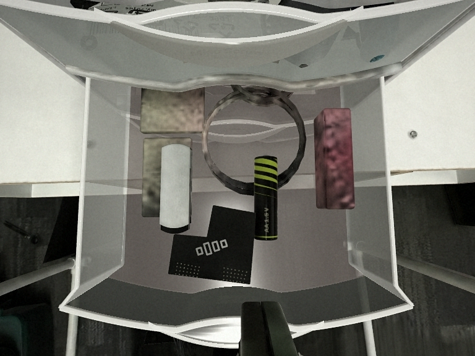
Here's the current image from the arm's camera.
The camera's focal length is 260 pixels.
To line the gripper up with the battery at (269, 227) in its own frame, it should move 0.4 in right and 1.1 in up.
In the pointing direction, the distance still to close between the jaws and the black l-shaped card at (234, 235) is 2.0 in.
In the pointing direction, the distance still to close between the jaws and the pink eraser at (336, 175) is 2.1 in.
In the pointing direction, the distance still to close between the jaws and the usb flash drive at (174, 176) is 2.3 in.
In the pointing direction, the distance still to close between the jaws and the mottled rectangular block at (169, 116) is 2.8 in.
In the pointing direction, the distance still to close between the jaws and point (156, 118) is 2.8 in.
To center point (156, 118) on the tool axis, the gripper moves 2.4 in left and 3.8 in up.
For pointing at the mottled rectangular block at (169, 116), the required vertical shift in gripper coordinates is up.
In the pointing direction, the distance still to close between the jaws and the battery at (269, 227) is 2.0 in.
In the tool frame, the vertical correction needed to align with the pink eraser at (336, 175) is 2.3 in up.
